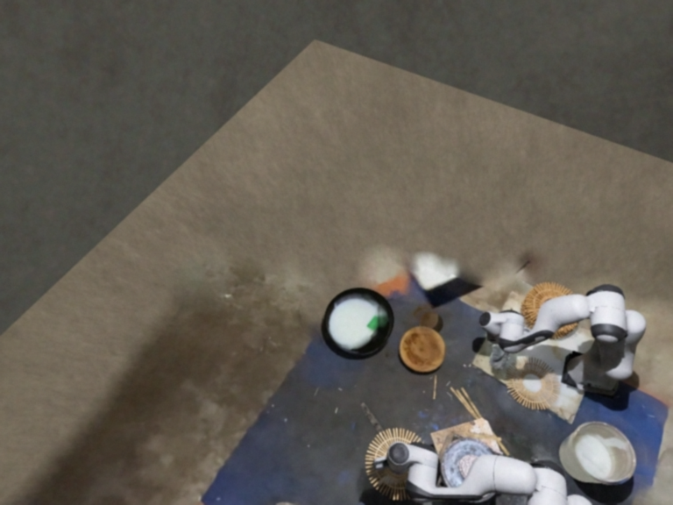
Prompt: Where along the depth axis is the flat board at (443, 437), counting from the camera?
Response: Approx. 1.92 meters

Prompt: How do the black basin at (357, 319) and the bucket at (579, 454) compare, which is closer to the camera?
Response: The bucket

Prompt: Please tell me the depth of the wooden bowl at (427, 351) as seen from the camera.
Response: Approx. 2.23 meters

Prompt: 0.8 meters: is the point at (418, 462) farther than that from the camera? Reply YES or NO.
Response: YES

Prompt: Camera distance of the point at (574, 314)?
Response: Approx. 1.61 meters

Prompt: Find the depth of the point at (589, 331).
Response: Approx. 2.27 meters

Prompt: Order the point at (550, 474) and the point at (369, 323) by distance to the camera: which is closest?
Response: The point at (550, 474)

